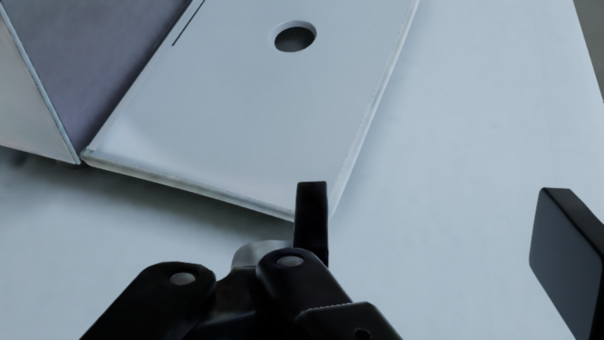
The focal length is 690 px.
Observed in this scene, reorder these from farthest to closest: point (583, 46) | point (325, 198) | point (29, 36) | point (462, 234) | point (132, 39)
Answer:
point (583, 46) > point (132, 39) > point (462, 234) > point (29, 36) > point (325, 198)

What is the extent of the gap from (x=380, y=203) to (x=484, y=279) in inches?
1.92

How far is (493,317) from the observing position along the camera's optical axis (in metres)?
0.23

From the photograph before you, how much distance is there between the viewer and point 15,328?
0.24 meters

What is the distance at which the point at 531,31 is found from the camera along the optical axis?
0.32 meters

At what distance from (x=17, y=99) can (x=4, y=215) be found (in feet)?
0.18

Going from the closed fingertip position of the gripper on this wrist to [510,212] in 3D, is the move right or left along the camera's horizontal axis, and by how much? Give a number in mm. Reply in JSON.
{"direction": "right", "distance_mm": 48}

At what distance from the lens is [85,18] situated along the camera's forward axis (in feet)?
0.81

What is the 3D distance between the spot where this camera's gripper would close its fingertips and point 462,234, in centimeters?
9.0

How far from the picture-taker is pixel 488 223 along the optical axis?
0.26 metres

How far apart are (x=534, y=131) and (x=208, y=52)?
0.459 feet

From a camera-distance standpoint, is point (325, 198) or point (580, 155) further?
point (580, 155)

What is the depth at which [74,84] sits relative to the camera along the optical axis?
0.25 m

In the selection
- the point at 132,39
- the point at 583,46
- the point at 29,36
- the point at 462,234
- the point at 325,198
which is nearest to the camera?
the point at 325,198

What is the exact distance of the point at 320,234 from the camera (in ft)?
0.44

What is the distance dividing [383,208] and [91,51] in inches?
4.90

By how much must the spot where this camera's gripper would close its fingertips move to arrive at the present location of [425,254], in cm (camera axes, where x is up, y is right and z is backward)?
(-2.0, 1.4, -8.0)

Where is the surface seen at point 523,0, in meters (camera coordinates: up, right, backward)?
(0.083, 0.108, -0.336)

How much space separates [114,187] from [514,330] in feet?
0.53

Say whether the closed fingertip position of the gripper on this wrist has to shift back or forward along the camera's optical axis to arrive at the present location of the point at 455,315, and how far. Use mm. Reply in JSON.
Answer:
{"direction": "forward", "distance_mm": 64}

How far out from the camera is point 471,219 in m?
0.26

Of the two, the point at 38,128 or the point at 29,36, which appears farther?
the point at 38,128

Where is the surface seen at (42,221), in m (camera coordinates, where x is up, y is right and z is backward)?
(-0.020, -0.102, -0.272)

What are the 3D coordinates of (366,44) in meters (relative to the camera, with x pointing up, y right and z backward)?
(0.053, 0.027, -0.289)

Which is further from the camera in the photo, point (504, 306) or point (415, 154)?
point (415, 154)

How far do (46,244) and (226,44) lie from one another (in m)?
0.11

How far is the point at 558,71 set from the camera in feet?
1.00
